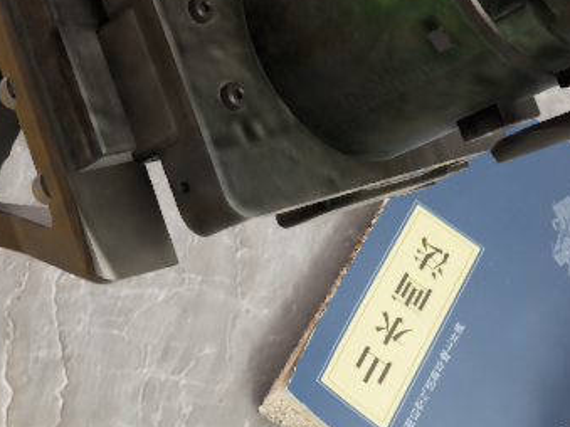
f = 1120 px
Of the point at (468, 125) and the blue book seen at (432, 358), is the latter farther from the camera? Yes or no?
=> Yes.
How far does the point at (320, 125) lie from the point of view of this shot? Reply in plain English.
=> Looking through the camera, the point at (320, 125) is about 22.5 cm away.
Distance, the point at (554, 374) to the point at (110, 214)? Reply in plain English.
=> Going straight from the point at (554, 374) to the point at (110, 214) covers 30.0 cm.
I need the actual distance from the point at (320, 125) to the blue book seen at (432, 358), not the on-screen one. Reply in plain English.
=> In the real scene, the point at (320, 125) and the blue book seen at (432, 358) are separated by 25.2 cm, point to point.
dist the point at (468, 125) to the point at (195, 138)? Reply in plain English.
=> The vector from the point at (468, 125) to the point at (195, 138) has a length of 5.4 cm.
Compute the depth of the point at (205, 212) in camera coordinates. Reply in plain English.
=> The range from the camera to the point at (205, 212) is 20.9 cm.
